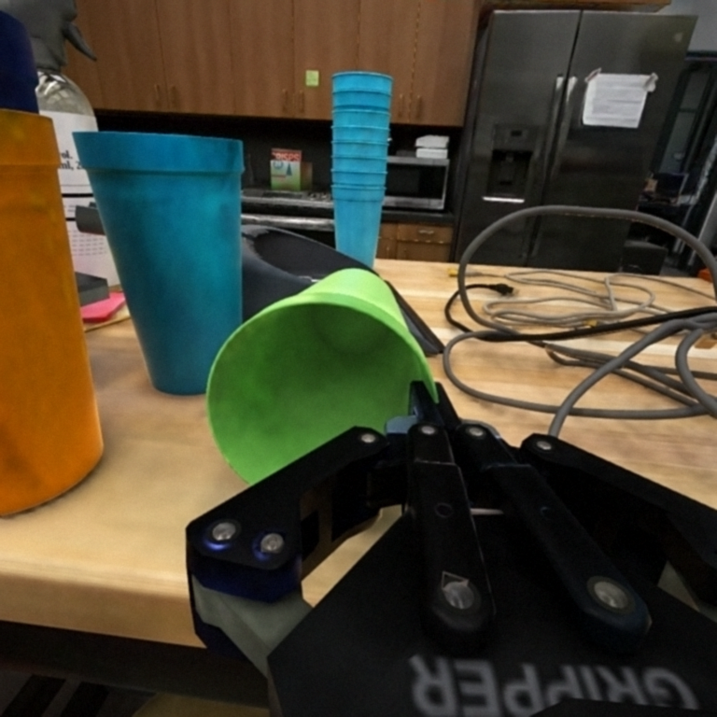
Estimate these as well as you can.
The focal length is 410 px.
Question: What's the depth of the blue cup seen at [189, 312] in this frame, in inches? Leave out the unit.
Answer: 9.5

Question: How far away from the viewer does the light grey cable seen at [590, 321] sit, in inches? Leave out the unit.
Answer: 15.2

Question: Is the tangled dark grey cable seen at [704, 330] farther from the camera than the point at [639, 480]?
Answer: yes

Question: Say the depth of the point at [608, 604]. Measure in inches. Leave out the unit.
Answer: 2.6

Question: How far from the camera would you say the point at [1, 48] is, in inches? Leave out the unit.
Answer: 5.0

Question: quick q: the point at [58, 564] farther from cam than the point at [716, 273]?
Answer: no

